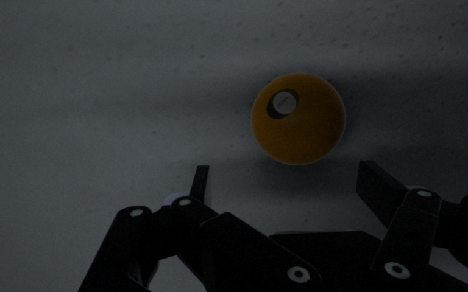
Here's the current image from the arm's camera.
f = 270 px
Does the end effector need a leftward or rightward shift to align with the surface at 191,73?
=> left
how far forward along the approach axis is the surface at 0,253 relative to the finger tips
=> 0.062m
How much should the hand move up or down, in its own frame, to line up with the surface at 191,73?
=> up 0.054m
What's the range from the camera to the surface at 269,158?
=> 0.228m
For a straight-on approach to the surface at 0,253, what lateral and vertical repositioning does the gripper need first?
=> left 0.255m, down 0.117m
